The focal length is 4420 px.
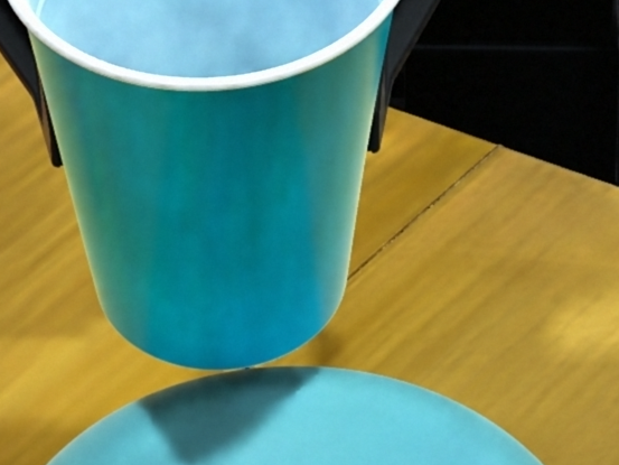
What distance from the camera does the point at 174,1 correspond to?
3.531 feet

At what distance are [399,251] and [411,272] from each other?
1.1 cm

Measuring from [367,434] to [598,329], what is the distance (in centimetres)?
16.8

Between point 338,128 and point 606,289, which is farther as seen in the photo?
point 606,289

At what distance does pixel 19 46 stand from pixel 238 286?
9.7 centimetres

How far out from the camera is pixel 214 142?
3.288ft

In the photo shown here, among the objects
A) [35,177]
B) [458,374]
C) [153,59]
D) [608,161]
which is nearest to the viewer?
[153,59]

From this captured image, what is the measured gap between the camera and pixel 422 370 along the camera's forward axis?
121.7 centimetres

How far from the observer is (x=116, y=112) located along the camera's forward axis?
1.00m

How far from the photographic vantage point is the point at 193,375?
121.6 cm

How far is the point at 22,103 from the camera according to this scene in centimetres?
133.2

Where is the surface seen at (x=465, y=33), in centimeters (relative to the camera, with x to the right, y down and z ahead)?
(5.7, -7.4, 163.3)

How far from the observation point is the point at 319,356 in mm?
1223

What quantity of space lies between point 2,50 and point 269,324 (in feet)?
0.33

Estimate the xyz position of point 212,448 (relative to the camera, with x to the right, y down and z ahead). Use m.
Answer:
(-0.024, 0.052, 1.075)

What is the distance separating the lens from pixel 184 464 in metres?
1.07
